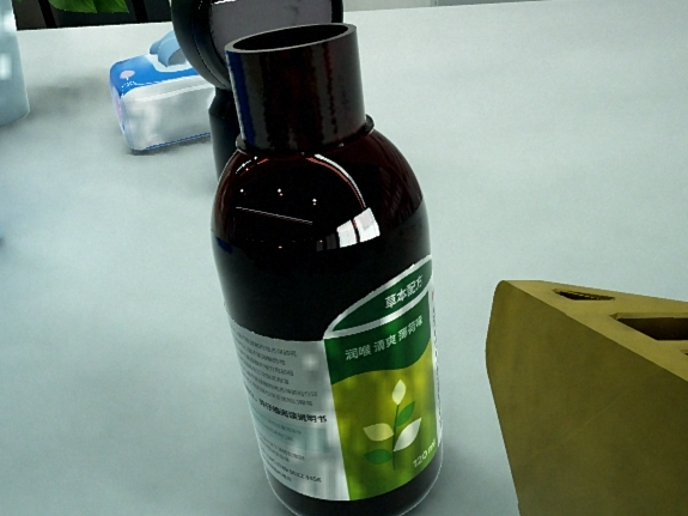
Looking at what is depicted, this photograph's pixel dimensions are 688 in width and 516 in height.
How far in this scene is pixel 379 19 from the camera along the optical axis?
2.871 ft

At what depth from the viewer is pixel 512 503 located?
0.160m

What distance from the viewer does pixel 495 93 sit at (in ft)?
1.587

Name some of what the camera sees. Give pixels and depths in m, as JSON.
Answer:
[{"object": "dark brown medicine bottle", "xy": [358, 450], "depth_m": 0.141}]

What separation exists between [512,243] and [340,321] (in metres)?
0.171

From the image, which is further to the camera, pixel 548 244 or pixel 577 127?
pixel 577 127

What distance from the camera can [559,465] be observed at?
0.226ft

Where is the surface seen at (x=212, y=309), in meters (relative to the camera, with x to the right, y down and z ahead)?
(-0.054, 0.021, 0.258)

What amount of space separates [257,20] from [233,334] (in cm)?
23.7

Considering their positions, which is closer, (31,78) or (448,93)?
(448,93)

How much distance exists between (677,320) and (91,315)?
244 millimetres

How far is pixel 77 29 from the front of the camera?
1.305 m

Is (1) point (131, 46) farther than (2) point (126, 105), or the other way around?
(1) point (131, 46)

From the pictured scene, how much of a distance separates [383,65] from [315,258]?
538 millimetres

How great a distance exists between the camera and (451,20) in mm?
791

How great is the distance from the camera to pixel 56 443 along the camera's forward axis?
0.648ft

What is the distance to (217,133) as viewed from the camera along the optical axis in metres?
0.357

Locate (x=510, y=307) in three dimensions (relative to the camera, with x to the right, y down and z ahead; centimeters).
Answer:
(2.1, 0.6, 8.3)
